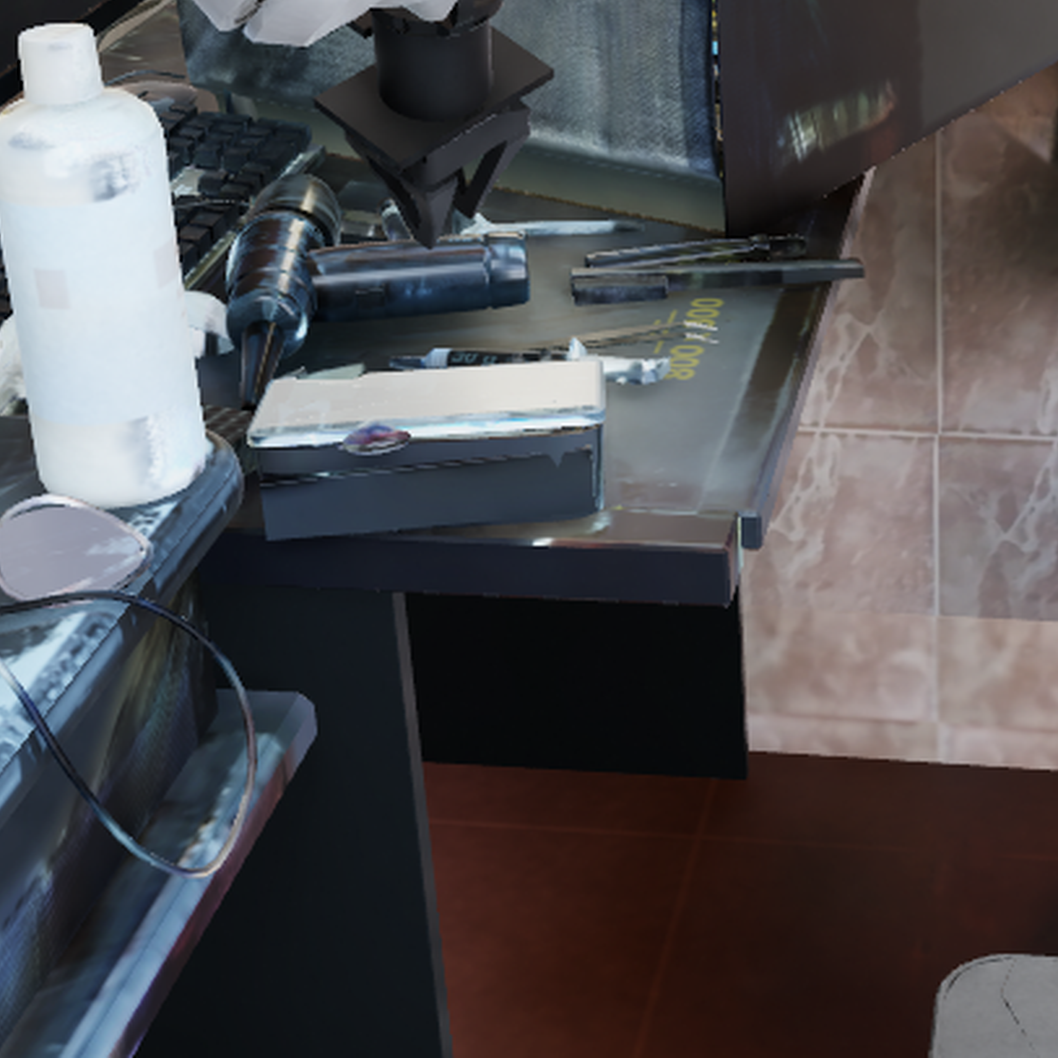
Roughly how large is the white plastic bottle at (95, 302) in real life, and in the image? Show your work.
Real size ≈ 16.7 cm
Opposite edges: (68, 104), (124, 506)
Size in the image = √((124 - 68)² + (506 - 104)²) = 406 px
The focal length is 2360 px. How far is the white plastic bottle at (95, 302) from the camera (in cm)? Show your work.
Depth = focal length · real size / size in the image = 2360 · 16.7 / 406 = 97.1 cm
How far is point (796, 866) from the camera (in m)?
2.083
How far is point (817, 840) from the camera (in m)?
2.117
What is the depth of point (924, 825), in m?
2.132
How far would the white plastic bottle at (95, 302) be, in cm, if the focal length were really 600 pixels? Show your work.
Depth = focal length · real size / size in the image = 600 · 16.7 / 406 = 24.7 cm
